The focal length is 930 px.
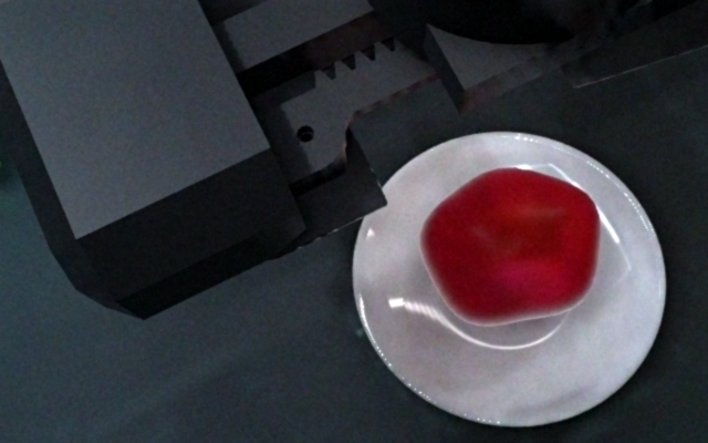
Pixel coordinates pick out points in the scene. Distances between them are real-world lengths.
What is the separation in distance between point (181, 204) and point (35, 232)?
0.20 metres

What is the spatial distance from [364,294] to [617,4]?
0.17m

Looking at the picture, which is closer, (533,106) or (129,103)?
(129,103)

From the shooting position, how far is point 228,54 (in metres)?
0.16

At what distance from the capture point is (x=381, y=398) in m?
0.30

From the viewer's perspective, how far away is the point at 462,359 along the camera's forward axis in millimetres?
297

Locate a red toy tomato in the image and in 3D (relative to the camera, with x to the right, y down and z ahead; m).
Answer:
[511,259], at (0.044, 0.011, 0.262)

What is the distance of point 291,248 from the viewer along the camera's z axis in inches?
6.88

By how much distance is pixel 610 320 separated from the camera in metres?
0.30

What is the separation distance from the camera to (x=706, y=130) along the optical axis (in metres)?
0.33

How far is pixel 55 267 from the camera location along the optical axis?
12.63 inches

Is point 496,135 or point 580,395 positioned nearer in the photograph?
point 580,395

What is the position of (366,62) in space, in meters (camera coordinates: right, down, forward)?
(0.002, -0.028, 0.164)

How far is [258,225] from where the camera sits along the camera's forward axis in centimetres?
15.2

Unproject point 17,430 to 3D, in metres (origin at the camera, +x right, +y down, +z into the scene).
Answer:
(-0.108, 0.067, 0.300)

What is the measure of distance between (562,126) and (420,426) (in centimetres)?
11.7

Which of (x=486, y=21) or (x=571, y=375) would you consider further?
(x=571, y=375)

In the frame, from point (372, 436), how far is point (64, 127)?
174 mm
